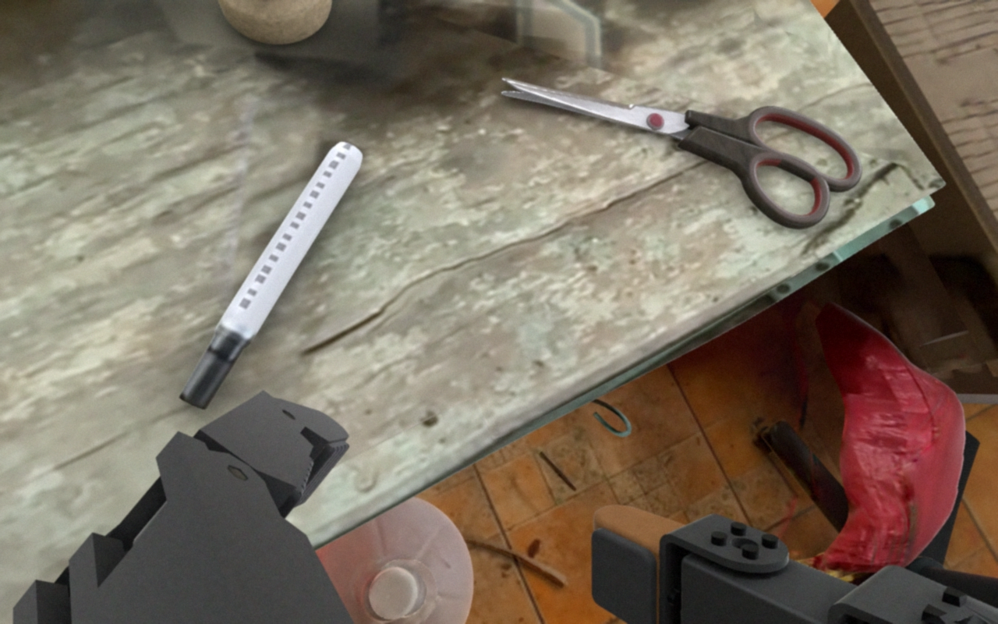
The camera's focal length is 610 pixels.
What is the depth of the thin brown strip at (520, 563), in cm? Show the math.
Actual size: about 16.4 cm
Edge pixels: (470, 539), (564, 584)
Size in pixels = sqrt((564 - 470)^2 + (584 - 539)^2) = 104 px
Distance from the camera = focal length * actual size / size in pixels = 610 * 16.4 / 104 = 96.2 cm
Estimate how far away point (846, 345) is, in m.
0.993
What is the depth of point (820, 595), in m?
0.130
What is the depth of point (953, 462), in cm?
88.7
